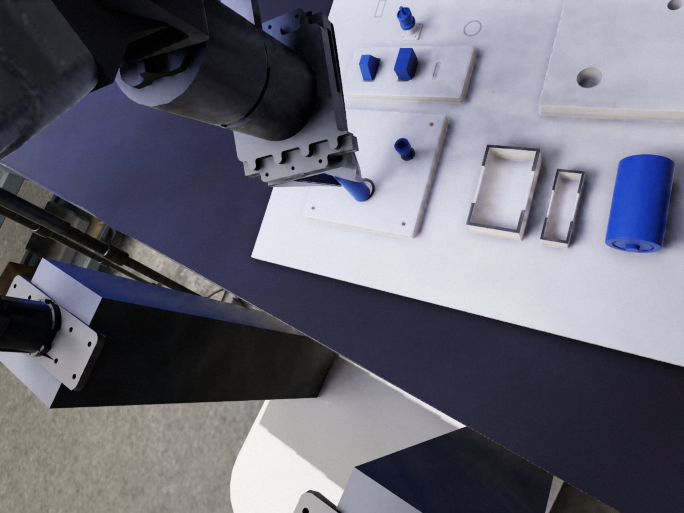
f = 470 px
Operator: Checking: how far is the large blue cylinder at (x=632, y=203) from pixel (x=86, y=280) in cm? Answer in a sentence.
Robot: The estimated distance from pixel (x=86, y=280) to the large blue cylinder at (x=632, y=203) is 59.9 centimetres.
Operator: How far does pixel (x=637, y=320) sit from pixel (x=142, y=411) in cm? Answer in a sentence.
Robot: The distance separating pixel (x=142, y=411) and pixel (x=637, y=320) is roughly 177.0 centimetres.
Operator: Which one is more distant from the lens: the large blue cylinder at (x=632, y=203) or pixel (x=142, y=411)? Answer in a sentence.
Robot: Between the large blue cylinder at (x=632, y=203) and pixel (x=142, y=411), the object deeper in the scene is pixel (x=142, y=411).
Operator: What is the distance between the camera and pixel (x=60, y=244) in cm? Answer in a sentence.
Robot: The camera is separated from pixel (x=60, y=244) by 181.9 centimetres.
Operator: I want to know how far pixel (x=86, y=280) is from the camera. I need it in cm. Answer in a sentence.
Robot: Along the camera's viewing axis, pixel (x=86, y=280) is 60.7 centimetres out.
